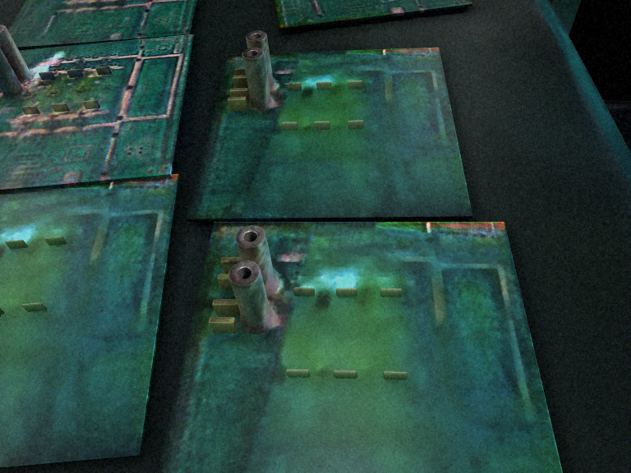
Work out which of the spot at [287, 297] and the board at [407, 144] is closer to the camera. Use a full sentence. In this photo, of the spot at [287, 297] and the board at [407, 144], the one closer to the camera is the spot at [287, 297].
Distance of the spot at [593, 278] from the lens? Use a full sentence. The picture puts the spot at [593, 278] at a depth of 20.1cm.
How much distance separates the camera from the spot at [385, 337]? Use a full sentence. The distance between the camera and the spot at [385, 337] comes out to 18.6cm.
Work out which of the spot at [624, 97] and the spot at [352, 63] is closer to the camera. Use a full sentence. Of the spot at [624, 97] and the spot at [352, 63], nearest the camera position is the spot at [352, 63].
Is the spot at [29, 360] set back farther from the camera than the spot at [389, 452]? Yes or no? Yes
